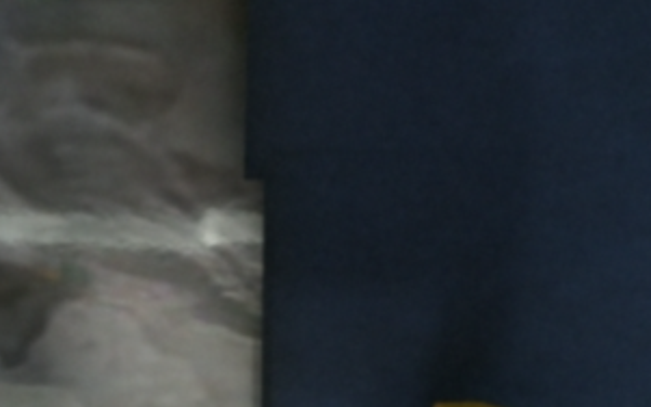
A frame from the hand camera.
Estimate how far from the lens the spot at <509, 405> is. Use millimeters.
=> 104
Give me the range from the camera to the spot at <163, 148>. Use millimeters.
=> 87
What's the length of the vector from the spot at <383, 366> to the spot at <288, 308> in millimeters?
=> 15
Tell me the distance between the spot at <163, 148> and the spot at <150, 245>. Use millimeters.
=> 13
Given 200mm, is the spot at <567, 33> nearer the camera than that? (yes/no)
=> Yes.
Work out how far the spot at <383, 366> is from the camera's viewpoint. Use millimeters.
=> 99
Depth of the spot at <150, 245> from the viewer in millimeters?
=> 94
